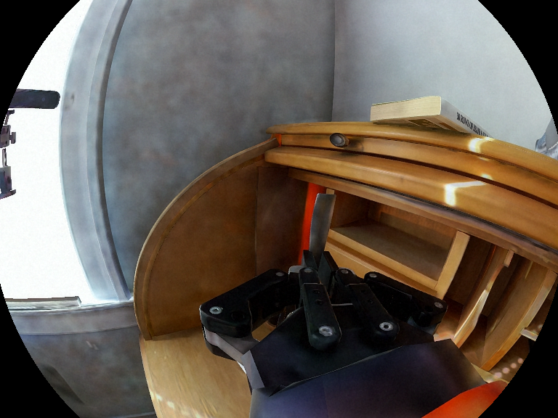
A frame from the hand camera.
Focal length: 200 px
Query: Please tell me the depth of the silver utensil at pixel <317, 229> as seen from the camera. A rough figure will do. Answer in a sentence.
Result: The camera's distance to the silver utensil at pixel <317, 229> comes out to 6 in.
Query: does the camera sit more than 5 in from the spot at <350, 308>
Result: Nope.
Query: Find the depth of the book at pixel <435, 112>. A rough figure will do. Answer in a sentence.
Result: The estimated depth of the book at pixel <435, 112> from the camera is 4 in.
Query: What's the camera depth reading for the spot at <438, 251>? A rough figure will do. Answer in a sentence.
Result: The estimated depth of the spot at <438, 251> from the camera is 10 in.
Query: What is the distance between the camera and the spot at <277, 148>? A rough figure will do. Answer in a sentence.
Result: The z-distance from the camera to the spot at <277, 148> is 13 in.
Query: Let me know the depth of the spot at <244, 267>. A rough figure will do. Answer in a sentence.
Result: Seen from the camera, the spot at <244, 267> lies at a depth of 16 in.
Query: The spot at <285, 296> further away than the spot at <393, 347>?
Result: Yep.
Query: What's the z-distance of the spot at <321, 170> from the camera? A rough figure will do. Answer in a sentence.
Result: The camera is separated from the spot at <321, 170> by 10 in.
